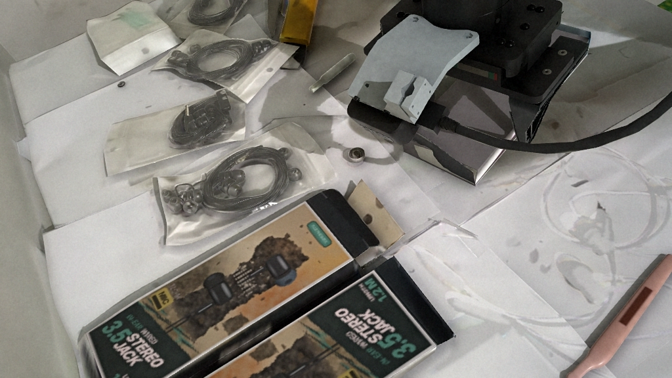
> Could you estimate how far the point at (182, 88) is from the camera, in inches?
22.7 inches
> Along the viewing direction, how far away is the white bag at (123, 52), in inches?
23.8 inches
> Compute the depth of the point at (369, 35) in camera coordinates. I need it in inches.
22.8 inches
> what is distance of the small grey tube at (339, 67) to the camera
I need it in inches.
21.3 inches
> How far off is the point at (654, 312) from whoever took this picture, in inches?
13.7 inches
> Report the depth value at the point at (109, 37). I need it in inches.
25.1 inches
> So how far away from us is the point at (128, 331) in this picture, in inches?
15.1 inches
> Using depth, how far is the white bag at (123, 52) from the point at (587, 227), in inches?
19.3 inches
